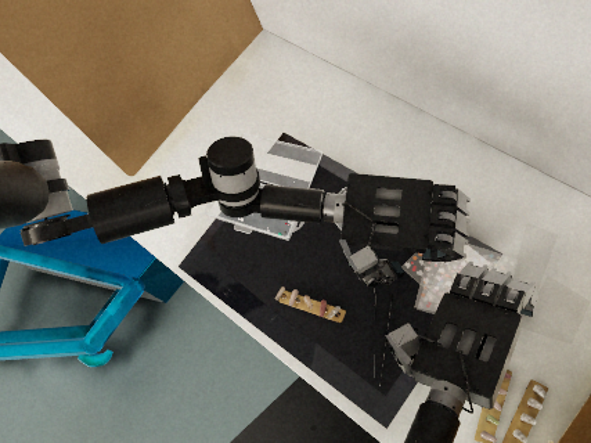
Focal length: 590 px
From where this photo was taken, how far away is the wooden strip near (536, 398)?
0.862 m.

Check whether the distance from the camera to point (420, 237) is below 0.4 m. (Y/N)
N.

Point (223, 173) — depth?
0.812 m.

